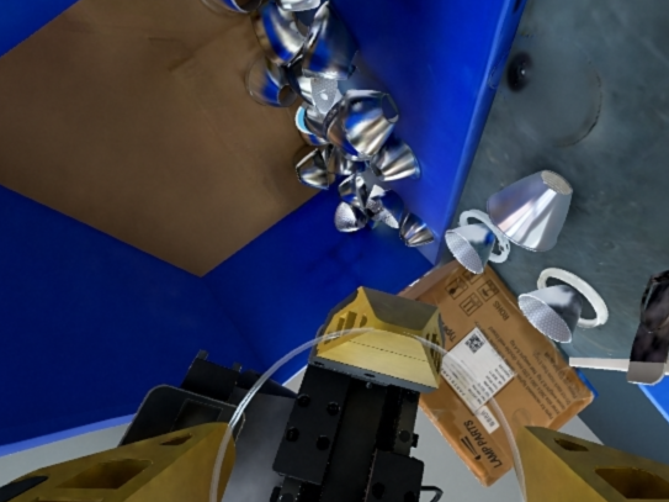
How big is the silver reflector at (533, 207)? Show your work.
Actual span ≈ 6.5 cm
Edge pixels: (495, 193), (565, 220)
Apparent span = √((565 − 495)² + (220 − 193)²) = 75 px
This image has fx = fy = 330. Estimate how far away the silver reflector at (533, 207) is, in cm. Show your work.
Depth = focal length × actual span ÷ apparent span = 330 × 6.5 ÷ 75 = 28.6 cm
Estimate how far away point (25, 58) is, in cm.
29.7
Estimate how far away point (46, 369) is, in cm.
27.2
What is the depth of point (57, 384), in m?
0.272
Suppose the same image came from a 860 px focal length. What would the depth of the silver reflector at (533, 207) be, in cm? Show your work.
Depth = focal length × actual span ÷ apparent span = 860 × 6.5 ÷ 75 = 74.5 cm
